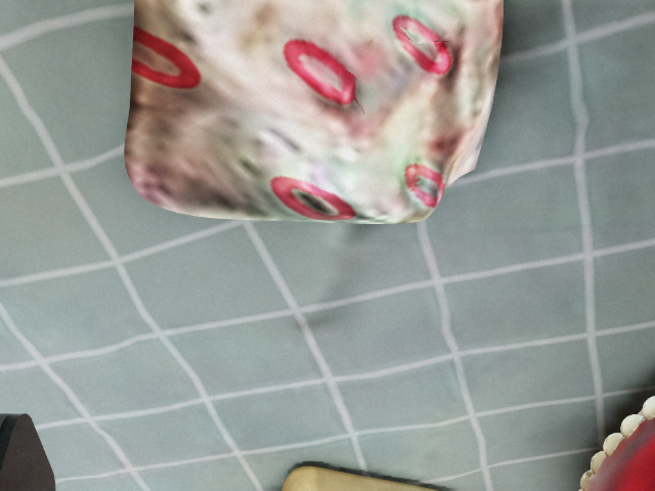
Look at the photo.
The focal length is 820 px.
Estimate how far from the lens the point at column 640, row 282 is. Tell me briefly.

26.8 cm or so.

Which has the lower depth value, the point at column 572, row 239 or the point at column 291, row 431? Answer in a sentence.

The point at column 572, row 239 is closer to the camera.

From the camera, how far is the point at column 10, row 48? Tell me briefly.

20.6 cm, roughly.

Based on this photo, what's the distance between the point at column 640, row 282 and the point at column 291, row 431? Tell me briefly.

Around 14.3 cm.

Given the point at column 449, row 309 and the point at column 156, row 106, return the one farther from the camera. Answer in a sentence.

It would be the point at column 449, row 309.

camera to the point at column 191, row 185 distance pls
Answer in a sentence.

The point at column 191, row 185 sits about 19.8 cm away.

